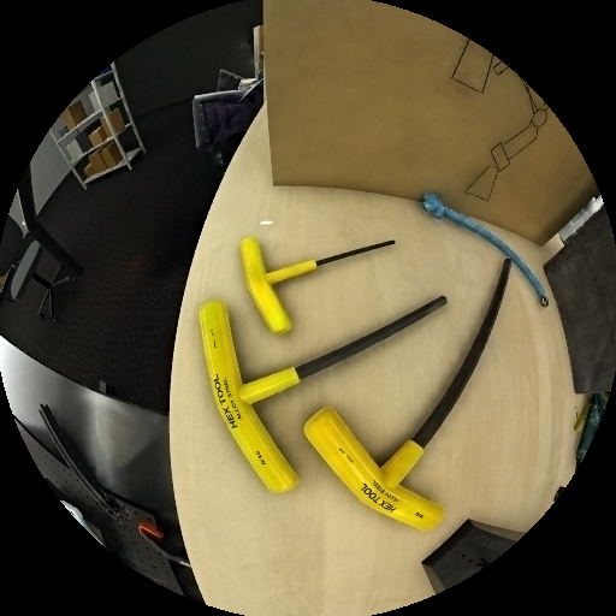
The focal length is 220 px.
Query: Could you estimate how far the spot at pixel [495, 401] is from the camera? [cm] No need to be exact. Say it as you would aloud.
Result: Thirteen centimetres.
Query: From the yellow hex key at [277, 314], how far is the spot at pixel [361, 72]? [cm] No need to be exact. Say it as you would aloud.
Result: Nineteen centimetres.
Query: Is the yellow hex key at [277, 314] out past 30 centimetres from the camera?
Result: No.
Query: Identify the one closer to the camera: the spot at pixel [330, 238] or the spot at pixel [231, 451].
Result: The spot at pixel [231, 451].
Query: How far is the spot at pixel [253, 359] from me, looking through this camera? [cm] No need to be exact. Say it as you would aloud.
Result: Fourteen centimetres.
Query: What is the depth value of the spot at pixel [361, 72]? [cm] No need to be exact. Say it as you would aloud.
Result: Nine centimetres.
